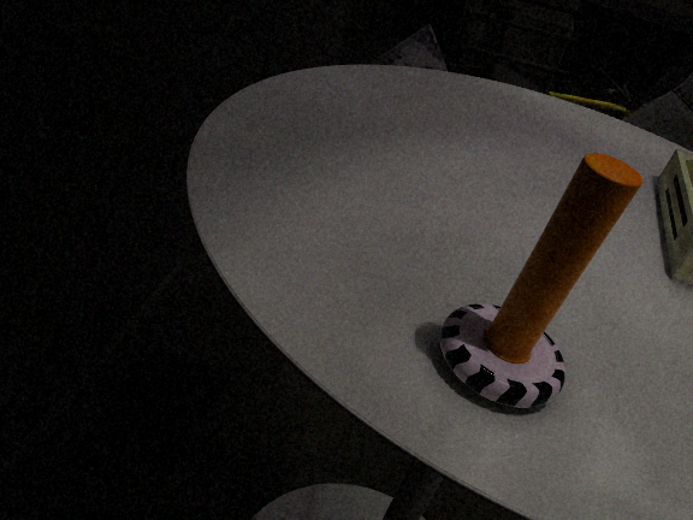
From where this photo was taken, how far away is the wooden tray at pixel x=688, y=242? The scene depth at the wooden tray at pixel x=688, y=242 is 28.3 in.
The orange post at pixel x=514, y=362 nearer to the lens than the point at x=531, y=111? Yes
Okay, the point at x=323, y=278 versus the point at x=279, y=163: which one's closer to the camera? Of the point at x=323, y=278 and the point at x=279, y=163, the one in front from the camera's view is the point at x=323, y=278.
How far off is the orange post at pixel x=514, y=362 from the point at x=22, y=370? The distance from the point at x=22, y=370 to the orange post at pixel x=514, y=362 is 49.3 in.
